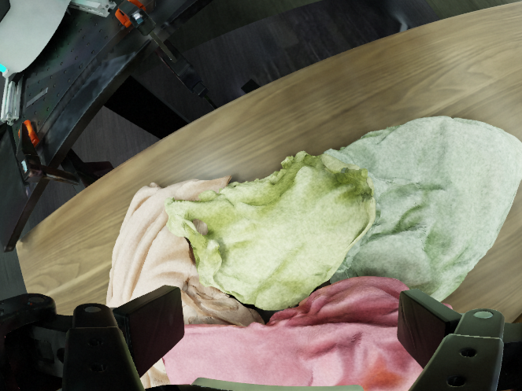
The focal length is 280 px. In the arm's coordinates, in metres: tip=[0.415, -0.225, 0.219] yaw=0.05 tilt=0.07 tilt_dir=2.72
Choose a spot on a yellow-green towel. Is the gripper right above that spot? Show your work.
Yellow-green towel: at (243, 245)
Spot straight below the gripper: (304, 265)
Offset right in the picture ≈ -0.055 m
Offset up in the picture ≈ 0.017 m
Picture right, in the arm's axes = (cos(yaw), sin(yaw)) = (cos(0.05), sin(0.05)) = (0.999, 0.050)
Picture up, in the arm's axes = (-sin(yaw), cos(yaw)) = (-0.050, 0.999)
Move = offset right · picture right + offset up · picture up = -0.055 · (0.999, 0.050) + 0.017 · (-0.050, 0.999) = (-0.056, 0.014) m
Goal = tip + move = (0.415, -0.225) + (-0.056, 0.014) = (0.359, -0.211) m
Distance to move = √((-0.056)² + 0.014²) = 0.058 m
Lined up (within 0.02 m)? 0.058 ≥ 0.02, so no
